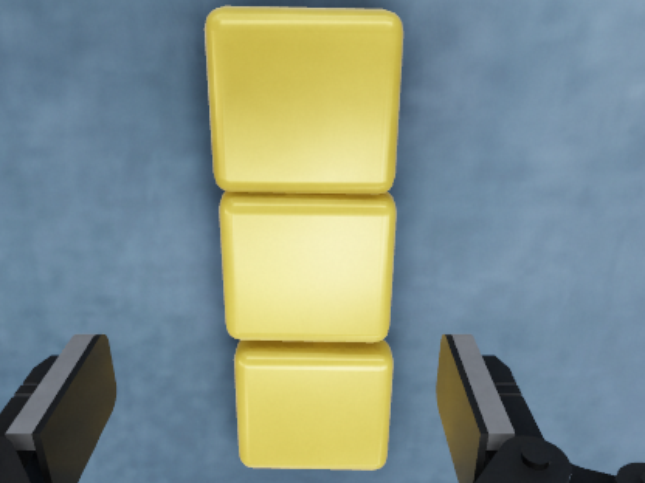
Between the spot at (380, 462) and the yellow square block seen at (279, 99), the greater distance from the camera belongs to the spot at (380, 462).
The real-world distance between the yellow square block seen at (279, 99) and the spot at (101, 423) is approximately 0.12 m.
The 3D distance between the spot at (327, 71) and the spot at (372, 284) comes to 0.08 m.
In the real scene, the spot at (375, 319) and the spot at (492, 363) are separated by 0.10 m, point to point.
The vector from the spot at (380, 462) to the spot at (265, 248) has a length of 0.12 m.
The distance from the camera to the spot at (375, 319) is 0.23 m.
The distance from the camera to the spot at (372, 284) is 0.23 m.
